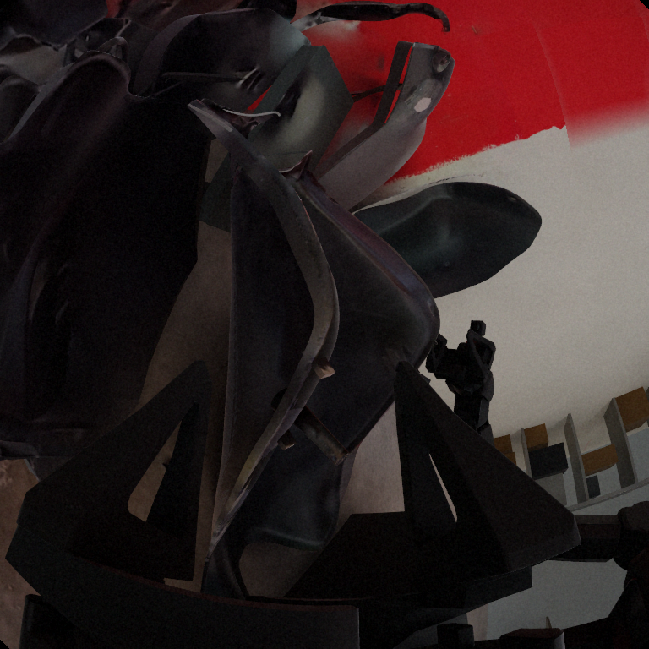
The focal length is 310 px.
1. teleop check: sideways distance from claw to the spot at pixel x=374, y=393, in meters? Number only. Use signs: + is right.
+0.085
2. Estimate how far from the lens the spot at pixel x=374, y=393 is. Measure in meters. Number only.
0.464
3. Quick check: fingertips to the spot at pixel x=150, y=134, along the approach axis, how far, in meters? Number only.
0.291
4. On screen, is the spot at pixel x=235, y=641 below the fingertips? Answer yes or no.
Yes.
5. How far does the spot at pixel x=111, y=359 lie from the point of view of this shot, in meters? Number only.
0.301
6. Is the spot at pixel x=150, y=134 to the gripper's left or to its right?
left
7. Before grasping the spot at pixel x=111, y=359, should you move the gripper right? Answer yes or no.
No.
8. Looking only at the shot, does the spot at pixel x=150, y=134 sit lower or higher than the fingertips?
Higher.
